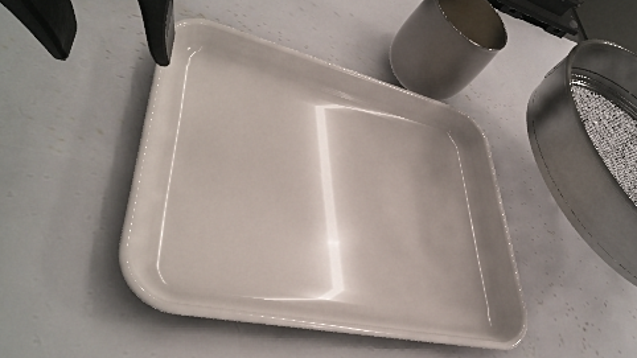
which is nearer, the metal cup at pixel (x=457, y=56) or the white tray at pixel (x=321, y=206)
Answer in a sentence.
The white tray is closer to the camera.
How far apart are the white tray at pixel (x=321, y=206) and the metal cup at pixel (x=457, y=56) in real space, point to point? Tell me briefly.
Estimated: 16 cm.
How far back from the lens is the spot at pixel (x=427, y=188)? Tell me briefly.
Depth: 38 cm.
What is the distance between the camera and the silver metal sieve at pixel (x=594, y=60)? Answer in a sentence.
That's 42 cm.
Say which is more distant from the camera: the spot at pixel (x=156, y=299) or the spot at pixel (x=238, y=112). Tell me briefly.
Farther: the spot at pixel (x=238, y=112)
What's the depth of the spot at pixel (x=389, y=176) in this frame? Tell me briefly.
About 37 cm from the camera.
